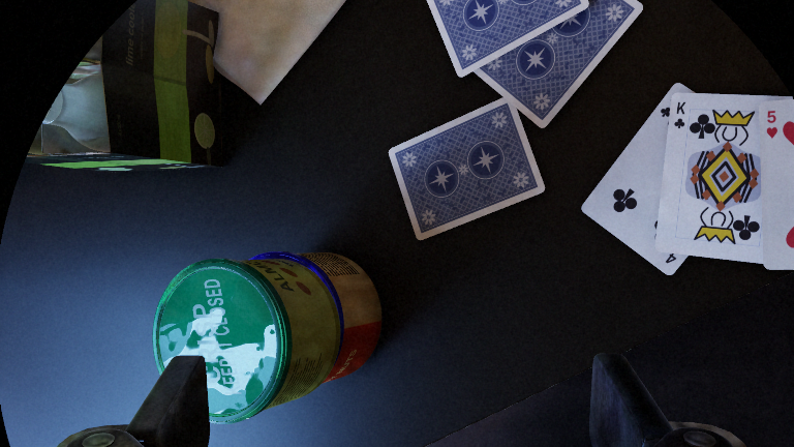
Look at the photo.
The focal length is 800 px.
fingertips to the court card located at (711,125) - 312 mm
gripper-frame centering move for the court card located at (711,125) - right 171 mm, up 24 mm
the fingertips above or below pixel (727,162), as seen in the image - below
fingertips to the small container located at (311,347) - 248 mm
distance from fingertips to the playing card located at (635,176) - 302 mm
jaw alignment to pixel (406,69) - right 6 mm, up 48 mm
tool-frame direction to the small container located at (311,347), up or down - down
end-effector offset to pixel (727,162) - right 178 mm, up 5 mm, forward 251 mm
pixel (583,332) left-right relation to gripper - right
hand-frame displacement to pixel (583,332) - right 108 mm, down 97 mm, forward 260 mm
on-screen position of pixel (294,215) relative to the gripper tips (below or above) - above
